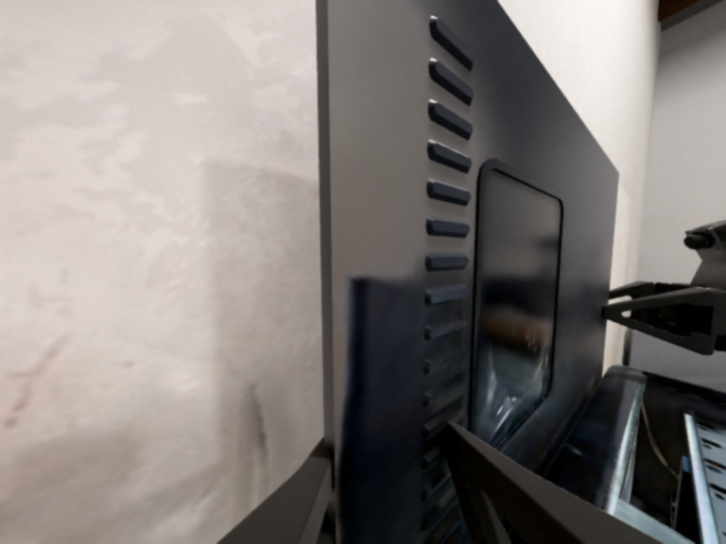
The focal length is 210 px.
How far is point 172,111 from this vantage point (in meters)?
0.10

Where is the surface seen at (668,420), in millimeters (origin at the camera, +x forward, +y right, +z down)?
(258, 375, 182)

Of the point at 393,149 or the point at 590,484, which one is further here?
the point at 590,484

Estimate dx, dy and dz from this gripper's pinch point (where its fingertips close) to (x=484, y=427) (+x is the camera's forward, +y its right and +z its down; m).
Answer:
(0.021, 0.048, 0.011)

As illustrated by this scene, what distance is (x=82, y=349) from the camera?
0.09 m

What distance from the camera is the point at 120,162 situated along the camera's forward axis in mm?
91

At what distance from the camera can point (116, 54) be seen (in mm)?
89

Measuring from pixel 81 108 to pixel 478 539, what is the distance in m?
0.21

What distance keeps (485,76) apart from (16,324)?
0.677 ft

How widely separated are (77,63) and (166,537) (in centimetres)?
22.1

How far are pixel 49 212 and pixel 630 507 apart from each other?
13.60 inches

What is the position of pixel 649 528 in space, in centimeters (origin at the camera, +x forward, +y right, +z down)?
(12.5, 17.0, 15.2)

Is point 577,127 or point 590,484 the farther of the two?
point 577,127

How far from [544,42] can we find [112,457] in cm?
64.5

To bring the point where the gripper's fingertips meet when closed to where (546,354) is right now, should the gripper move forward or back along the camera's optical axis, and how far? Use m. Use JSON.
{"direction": "forward", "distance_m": 0.069}

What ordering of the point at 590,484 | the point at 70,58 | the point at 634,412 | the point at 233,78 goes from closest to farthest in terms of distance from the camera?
the point at 70,58 → the point at 233,78 → the point at 590,484 → the point at 634,412

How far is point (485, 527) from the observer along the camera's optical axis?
0.198ft

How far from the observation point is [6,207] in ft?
0.25

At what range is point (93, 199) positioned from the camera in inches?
3.46

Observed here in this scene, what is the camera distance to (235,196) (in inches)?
4.56

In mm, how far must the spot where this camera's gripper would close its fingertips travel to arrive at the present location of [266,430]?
94

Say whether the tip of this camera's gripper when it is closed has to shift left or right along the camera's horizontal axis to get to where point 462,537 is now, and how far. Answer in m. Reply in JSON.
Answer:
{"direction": "right", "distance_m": 0.034}

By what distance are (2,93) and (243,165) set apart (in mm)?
75

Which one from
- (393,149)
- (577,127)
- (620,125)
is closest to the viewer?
(393,149)

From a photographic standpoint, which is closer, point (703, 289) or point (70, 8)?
point (70, 8)

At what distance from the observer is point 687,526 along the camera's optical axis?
18.3 cm

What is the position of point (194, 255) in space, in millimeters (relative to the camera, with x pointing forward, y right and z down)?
(107, -86, -8)
